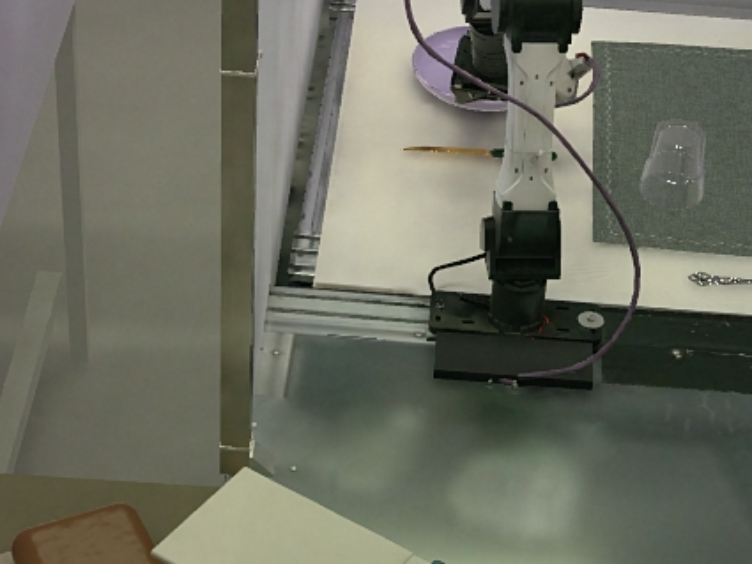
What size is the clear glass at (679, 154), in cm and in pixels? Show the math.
Actual size ≈ 11.2 cm
Endpoints: (666, 208), (688, 122)
Apparent size = √((688 - 666)² + (208 - 122)²) = 89 px
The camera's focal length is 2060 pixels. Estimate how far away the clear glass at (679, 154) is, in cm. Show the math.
Distance = focal length × actual size / apparent size = 2060 × 11.2 / 89 = 259.2 cm
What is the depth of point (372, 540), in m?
1.957
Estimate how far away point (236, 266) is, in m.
2.001
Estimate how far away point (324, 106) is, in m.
2.773
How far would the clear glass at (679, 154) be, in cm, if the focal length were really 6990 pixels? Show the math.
Distance = focal length × actual size / apparent size = 6990 × 11.2 / 89 = 879.6 cm
